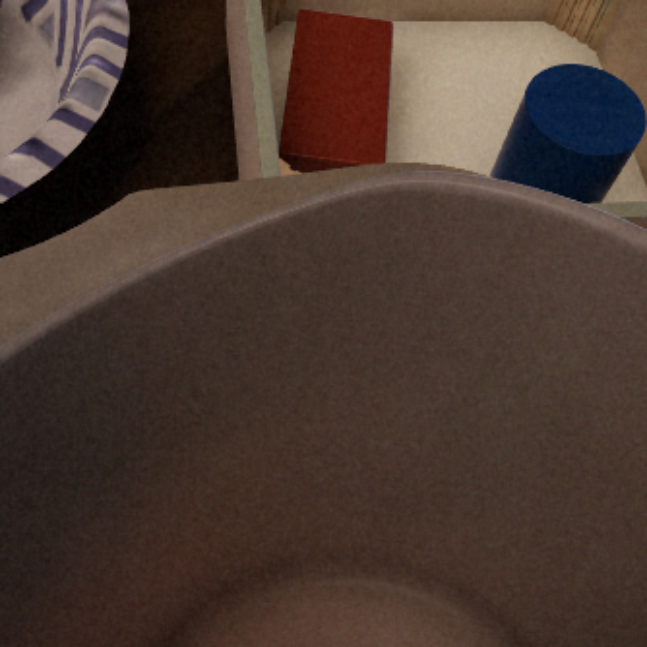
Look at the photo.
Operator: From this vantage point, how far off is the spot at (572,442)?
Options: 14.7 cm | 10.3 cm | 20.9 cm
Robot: 10.3 cm
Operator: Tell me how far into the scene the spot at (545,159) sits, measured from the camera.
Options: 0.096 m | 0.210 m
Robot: 0.210 m
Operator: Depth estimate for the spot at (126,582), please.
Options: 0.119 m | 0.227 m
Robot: 0.119 m
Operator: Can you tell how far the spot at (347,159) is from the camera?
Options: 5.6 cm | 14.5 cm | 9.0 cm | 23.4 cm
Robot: 23.4 cm
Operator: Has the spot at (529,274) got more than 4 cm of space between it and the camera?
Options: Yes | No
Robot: Yes
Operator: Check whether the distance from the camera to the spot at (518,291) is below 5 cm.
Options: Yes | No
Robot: No
